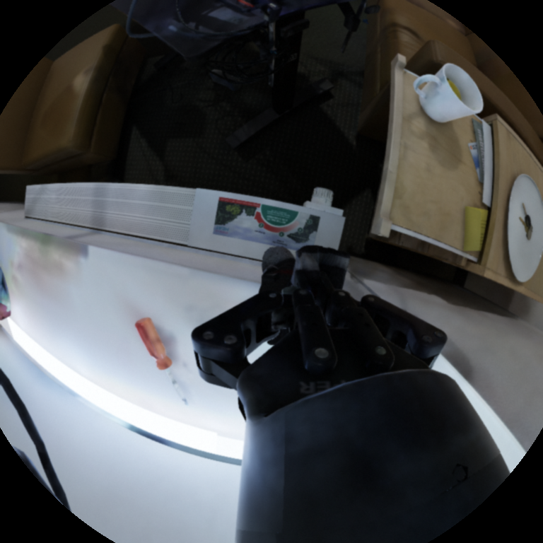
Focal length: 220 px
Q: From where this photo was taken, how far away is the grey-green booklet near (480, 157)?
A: 0.257 meters.
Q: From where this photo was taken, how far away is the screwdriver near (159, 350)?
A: 0.287 meters.
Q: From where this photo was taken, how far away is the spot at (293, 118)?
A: 0.864 meters.
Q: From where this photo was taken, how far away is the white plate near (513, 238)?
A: 0.256 meters.
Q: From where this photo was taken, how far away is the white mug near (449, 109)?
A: 0.195 meters.
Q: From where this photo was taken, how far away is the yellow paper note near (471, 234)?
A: 0.289 meters.
